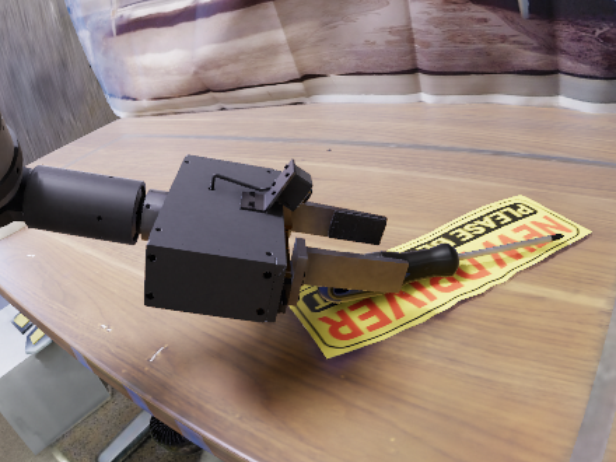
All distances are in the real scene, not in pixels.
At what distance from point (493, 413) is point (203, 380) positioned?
204 millimetres

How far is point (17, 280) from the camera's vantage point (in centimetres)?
57.3

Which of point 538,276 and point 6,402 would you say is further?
point 6,402

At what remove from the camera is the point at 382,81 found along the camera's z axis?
0.862 metres

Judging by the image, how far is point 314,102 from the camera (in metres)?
0.978

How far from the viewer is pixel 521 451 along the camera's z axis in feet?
0.798

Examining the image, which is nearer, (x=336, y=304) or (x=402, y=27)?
(x=336, y=304)

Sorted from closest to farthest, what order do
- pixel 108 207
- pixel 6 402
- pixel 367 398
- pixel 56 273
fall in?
1. pixel 367 398
2. pixel 108 207
3. pixel 56 273
4. pixel 6 402

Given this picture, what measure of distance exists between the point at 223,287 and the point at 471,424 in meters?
0.166

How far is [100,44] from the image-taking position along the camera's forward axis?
1230 mm

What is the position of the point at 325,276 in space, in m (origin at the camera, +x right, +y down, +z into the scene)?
(0.012, 0.031, 0.341)

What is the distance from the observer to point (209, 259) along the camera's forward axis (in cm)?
28.7

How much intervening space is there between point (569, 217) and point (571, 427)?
0.249m

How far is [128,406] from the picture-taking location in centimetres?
158.0

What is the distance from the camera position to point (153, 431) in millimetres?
1387

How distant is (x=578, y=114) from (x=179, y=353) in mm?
645

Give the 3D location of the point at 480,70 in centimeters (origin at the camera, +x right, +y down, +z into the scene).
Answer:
(27.1, -25.9, 74.8)
